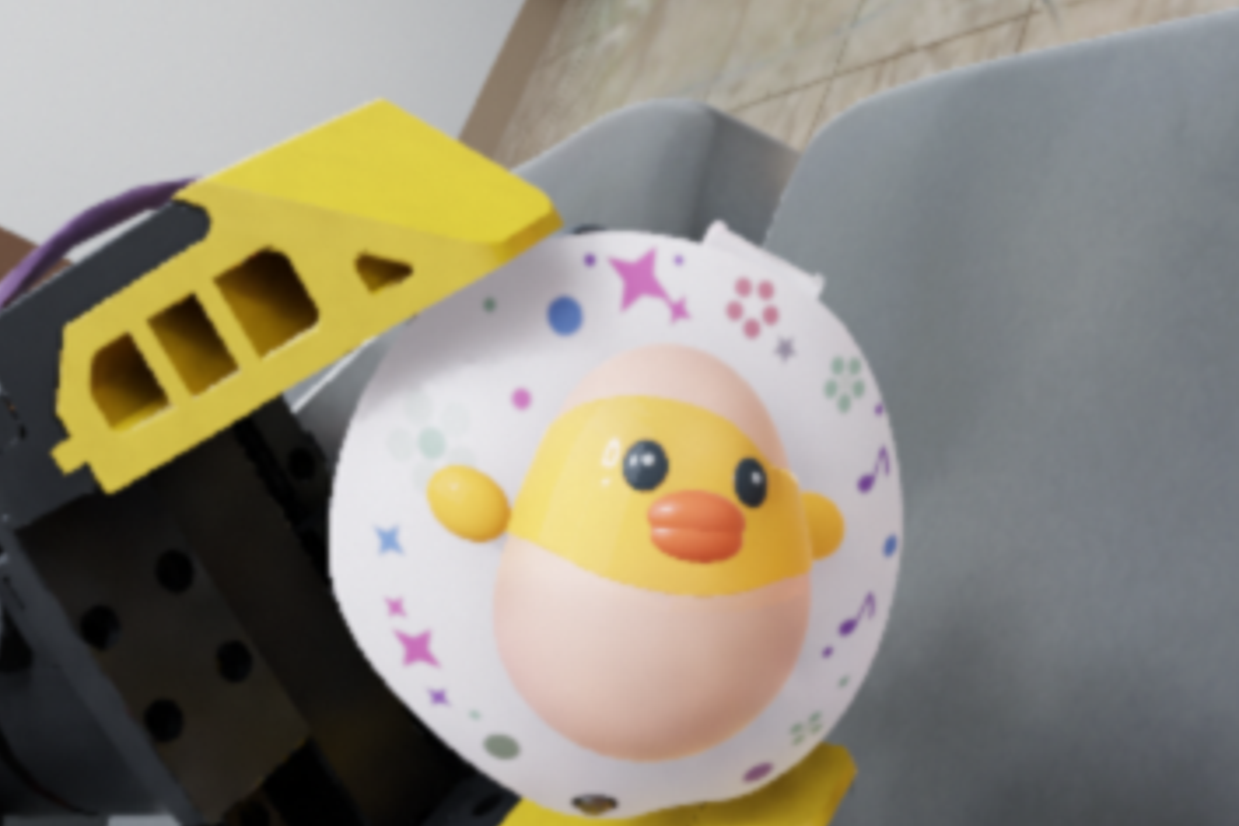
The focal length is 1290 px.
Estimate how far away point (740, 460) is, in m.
0.127
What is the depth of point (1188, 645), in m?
0.266
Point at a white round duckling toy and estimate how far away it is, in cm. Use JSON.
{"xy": [502, 519], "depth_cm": 13.5}
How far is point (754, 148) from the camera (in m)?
0.647
